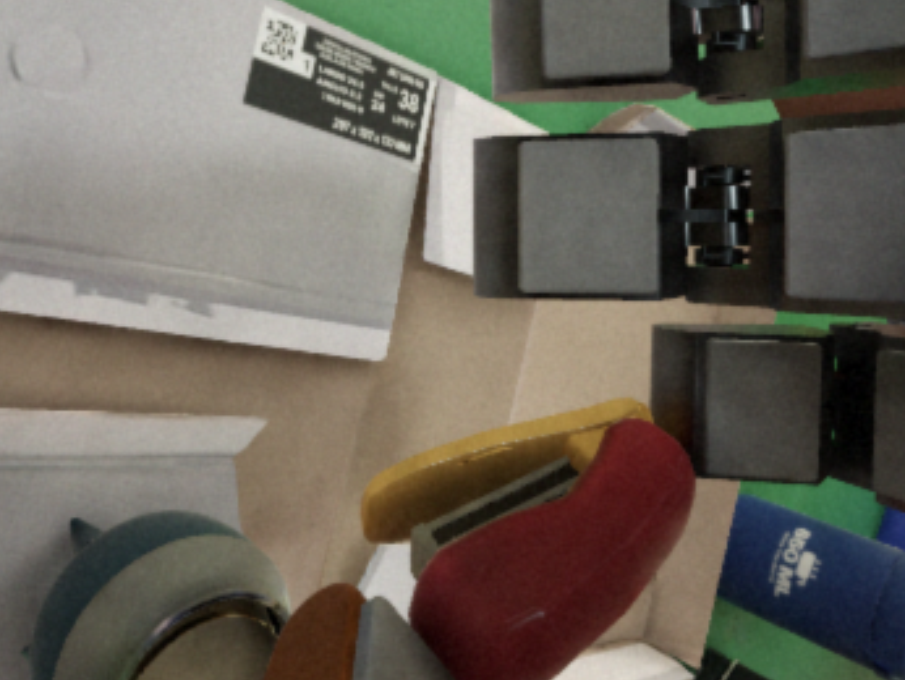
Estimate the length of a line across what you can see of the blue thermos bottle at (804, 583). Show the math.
Real size ≈ 8.1 cm
Edge pixels: (787, 629), (827, 523)
Size in pixels = √((827 - 787)² + (629 - 523)²) = 113 px
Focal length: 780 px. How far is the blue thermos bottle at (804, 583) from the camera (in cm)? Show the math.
Depth = focal length × real size / size in pixels = 780 × 8.1 / 113 = 55.9 cm
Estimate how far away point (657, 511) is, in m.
0.131
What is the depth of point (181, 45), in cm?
29.0
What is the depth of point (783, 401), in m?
0.148
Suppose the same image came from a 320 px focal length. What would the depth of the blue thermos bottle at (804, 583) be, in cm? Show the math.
Depth = focal length × real size / size in pixels = 320 × 8.1 / 113 = 22.9 cm
